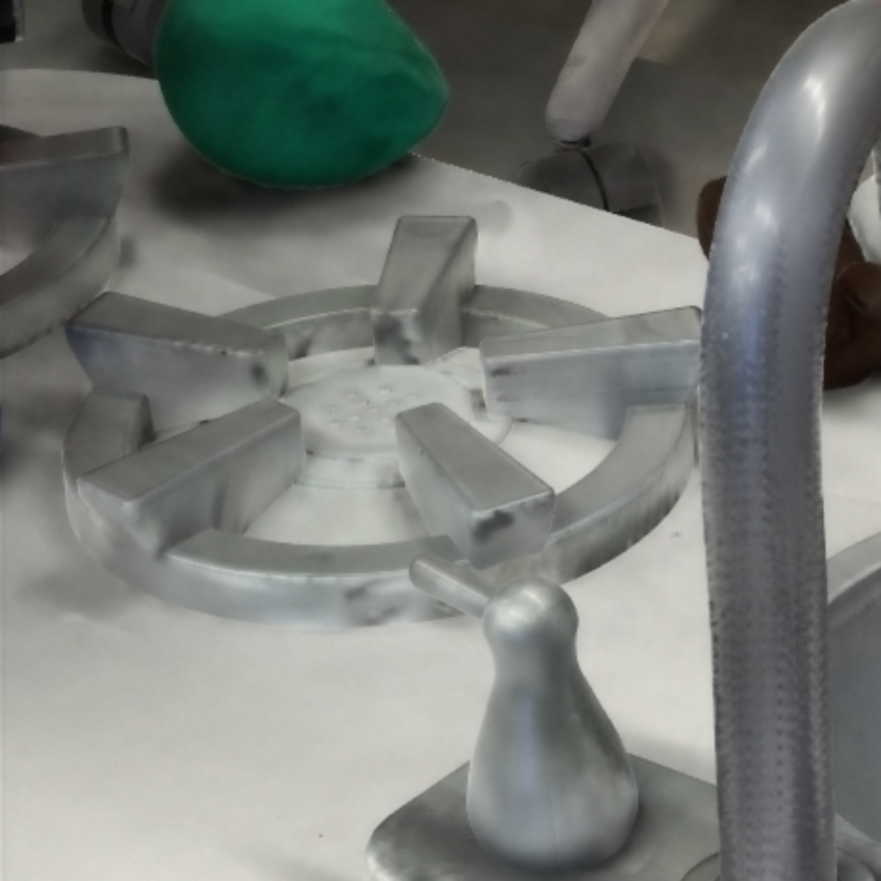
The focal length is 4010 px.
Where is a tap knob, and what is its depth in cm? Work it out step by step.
Location: (524, 782)
Edge pixels: (499, 587), (569, 871)
Size in the image = sqrt((569 - 499)^2 + (871 - 587)^2) = 292 px
Actual size ≈ 5.1 cm
Depth = focal length * actual size / size in the image = 4010 * 5.1 / 292 = 70.0 cm
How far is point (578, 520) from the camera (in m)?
0.806
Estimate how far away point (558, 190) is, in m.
1.865
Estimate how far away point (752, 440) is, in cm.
61.6
